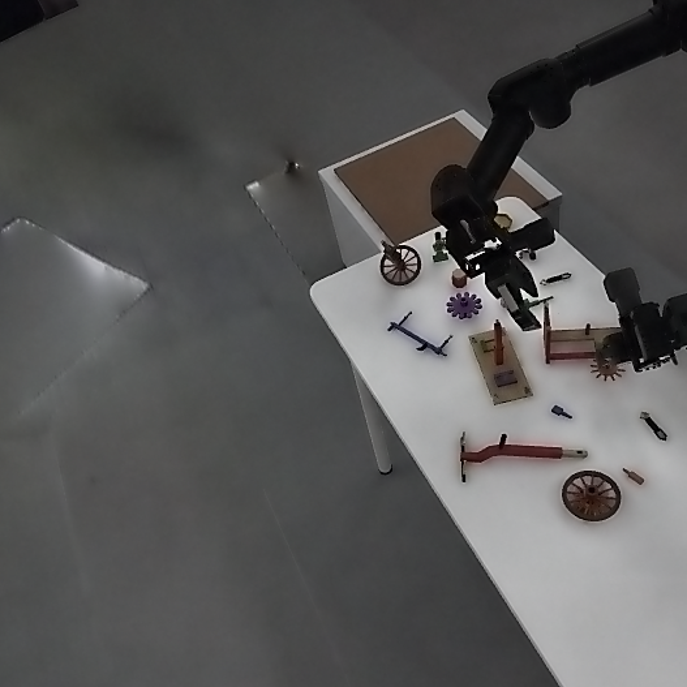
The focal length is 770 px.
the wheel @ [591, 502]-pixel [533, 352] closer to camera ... the wheel @ [591, 502]
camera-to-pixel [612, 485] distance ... 1.38 m
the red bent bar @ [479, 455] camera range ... 1.48 m
